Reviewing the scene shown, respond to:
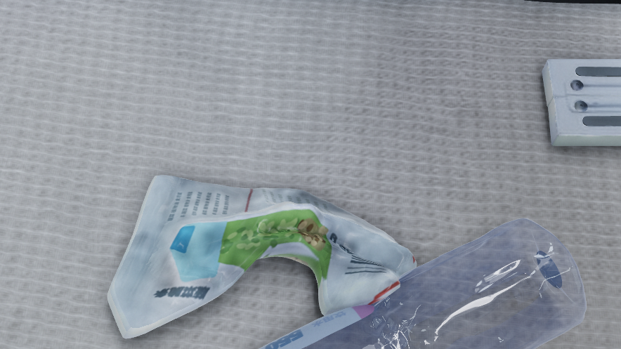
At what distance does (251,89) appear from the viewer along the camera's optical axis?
535 millimetres

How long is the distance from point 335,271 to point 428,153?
0.118 meters

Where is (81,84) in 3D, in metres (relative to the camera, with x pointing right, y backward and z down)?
(-0.162, -0.538, -0.064)

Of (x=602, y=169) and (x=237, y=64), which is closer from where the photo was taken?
(x=602, y=169)

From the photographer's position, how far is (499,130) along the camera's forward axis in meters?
0.518

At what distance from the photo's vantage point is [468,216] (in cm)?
49.1

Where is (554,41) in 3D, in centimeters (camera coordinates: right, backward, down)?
(17.7, -55.0, -9.7)

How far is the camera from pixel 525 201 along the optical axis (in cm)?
49.5

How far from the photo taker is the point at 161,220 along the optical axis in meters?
0.471

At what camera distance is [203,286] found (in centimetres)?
42.8

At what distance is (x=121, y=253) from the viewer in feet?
1.584

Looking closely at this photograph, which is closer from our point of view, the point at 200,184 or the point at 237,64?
the point at 200,184

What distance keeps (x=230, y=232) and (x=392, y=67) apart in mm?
180

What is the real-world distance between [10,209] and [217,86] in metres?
0.161

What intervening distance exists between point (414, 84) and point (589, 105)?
0.387ft

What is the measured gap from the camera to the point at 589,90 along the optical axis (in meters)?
0.514

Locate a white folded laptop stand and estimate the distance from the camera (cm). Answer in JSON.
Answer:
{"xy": [596, 109], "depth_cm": 50.7}

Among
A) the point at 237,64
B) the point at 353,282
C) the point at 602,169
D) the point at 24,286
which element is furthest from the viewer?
the point at 237,64
